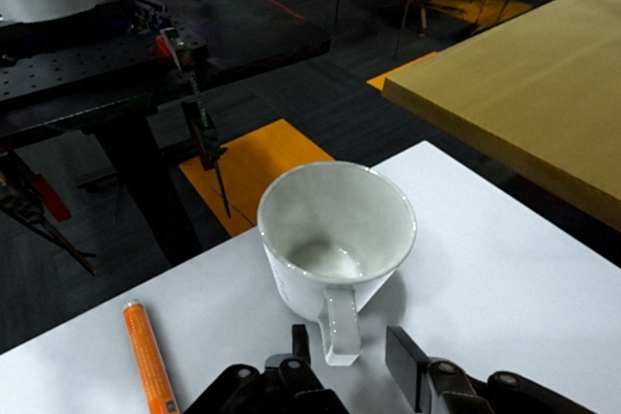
**How far do I shift left or right to line up with the orange marker?**
Left: 106 mm

**From the tips of the fingers, how far forward along the approach axis is the white mug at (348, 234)?**
98 mm

**Figure out whether the white mug lies left or right of the hand.**
Right

**In the image from the wrist camera, what shift lines the gripper up on the surface at (131, 4)?**
Left: 219 mm, up: 310 mm

**How far above or below the gripper's pointing line is the orange marker in the wrist camera image?**
Down: 56 mm

**Forward gap along the gripper's axis between gripper tips and the orange marker?**
23 mm

